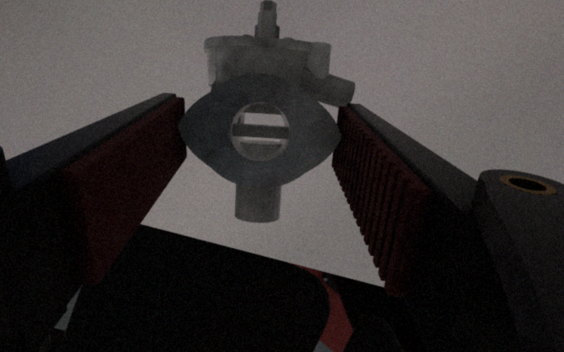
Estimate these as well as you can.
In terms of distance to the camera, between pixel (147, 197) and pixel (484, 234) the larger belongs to pixel (147, 197).
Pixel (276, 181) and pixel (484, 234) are 3.1 in apart.
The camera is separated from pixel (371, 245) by 2.9 in.
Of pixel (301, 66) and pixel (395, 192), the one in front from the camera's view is pixel (395, 192).
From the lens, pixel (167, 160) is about 4.0 in away.
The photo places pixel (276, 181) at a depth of 4.5 in.
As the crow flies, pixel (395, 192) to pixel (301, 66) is 2.7 in.
